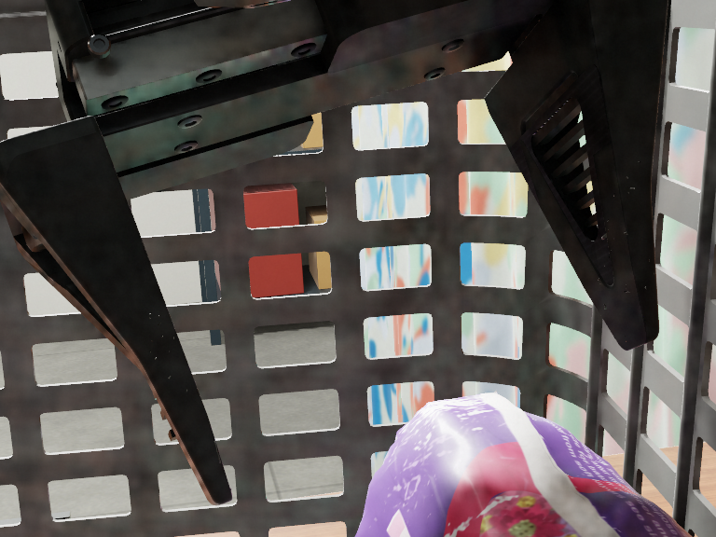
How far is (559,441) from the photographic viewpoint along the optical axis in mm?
264

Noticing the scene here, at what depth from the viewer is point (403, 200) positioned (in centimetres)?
161.5

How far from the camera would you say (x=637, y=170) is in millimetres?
244

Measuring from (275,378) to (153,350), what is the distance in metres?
0.171

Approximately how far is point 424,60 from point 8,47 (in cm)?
16.3

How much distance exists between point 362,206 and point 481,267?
0.744 m

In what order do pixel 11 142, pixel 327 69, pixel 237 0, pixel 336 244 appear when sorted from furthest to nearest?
pixel 336 244
pixel 327 69
pixel 11 142
pixel 237 0

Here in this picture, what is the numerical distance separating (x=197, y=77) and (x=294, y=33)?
0.021 metres

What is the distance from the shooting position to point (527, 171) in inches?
11.26

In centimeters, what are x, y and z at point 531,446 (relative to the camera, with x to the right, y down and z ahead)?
(3.8, 3.9, 25.8)

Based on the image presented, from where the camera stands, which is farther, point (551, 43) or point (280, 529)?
point (280, 529)

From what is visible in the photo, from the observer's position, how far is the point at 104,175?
21.2 cm

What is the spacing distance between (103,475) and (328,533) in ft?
0.692

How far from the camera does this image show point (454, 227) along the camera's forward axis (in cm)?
38.4

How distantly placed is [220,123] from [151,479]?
0.577 ft

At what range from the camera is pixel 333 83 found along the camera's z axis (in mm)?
252

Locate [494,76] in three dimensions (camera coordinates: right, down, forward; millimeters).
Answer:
(43, -61, 373)

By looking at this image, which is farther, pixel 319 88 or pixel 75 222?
pixel 319 88

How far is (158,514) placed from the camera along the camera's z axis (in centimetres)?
39.1

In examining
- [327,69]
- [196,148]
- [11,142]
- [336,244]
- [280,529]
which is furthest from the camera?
[280,529]

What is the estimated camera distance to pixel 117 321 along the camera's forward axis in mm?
216

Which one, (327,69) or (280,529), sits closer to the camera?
(327,69)

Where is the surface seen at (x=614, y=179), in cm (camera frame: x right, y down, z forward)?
(5.3, -1.8, 24.4)
